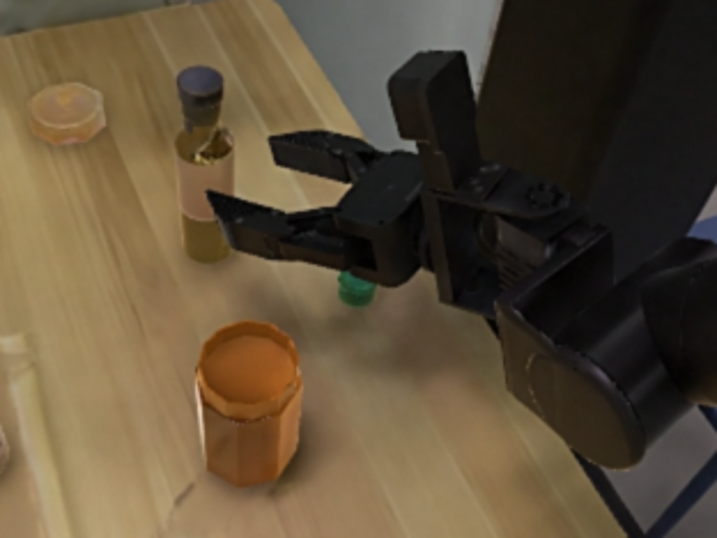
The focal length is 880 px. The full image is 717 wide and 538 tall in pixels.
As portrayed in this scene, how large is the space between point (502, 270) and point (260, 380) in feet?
0.565

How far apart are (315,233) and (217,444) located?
0.507 feet

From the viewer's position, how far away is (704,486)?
45.30 inches

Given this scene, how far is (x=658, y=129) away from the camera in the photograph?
623 millimetres

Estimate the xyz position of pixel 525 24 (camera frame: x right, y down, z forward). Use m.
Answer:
(0.124, -0.183, 0.637)

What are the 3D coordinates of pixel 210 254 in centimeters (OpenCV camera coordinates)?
(-12.3, -1.3, 74.0)

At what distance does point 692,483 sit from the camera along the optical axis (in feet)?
3.831

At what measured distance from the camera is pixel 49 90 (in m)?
0.835

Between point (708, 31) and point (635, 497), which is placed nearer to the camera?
point (708, 31)

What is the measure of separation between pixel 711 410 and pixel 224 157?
70.9 cm

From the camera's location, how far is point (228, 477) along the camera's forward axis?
628 mm

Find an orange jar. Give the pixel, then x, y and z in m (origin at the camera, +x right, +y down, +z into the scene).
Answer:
(258,359), at (-0.066, 0.059, 0.590)

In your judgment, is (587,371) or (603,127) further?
(603,127)

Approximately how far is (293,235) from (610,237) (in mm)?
210

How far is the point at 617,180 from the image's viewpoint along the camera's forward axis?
65.4 centimetres

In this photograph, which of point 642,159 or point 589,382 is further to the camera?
point 642,159

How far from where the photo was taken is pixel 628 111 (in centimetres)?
58.7

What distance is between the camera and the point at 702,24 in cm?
54.5
